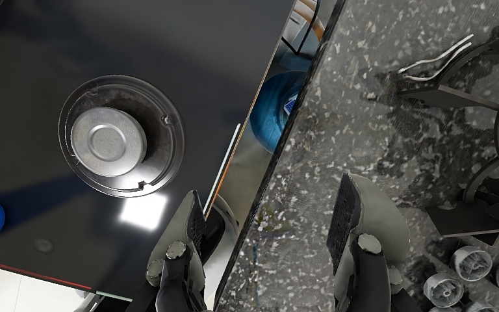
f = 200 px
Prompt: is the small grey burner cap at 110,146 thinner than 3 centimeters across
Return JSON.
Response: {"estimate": false}

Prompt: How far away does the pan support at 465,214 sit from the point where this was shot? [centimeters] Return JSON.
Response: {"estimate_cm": 21.3}

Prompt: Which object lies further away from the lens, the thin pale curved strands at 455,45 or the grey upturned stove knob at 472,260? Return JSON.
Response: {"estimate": "grey upturned stove knob"}

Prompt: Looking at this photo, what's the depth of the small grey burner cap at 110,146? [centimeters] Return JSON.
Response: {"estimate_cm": 20.9}

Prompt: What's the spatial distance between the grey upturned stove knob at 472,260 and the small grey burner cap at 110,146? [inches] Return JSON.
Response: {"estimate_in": 17.5}

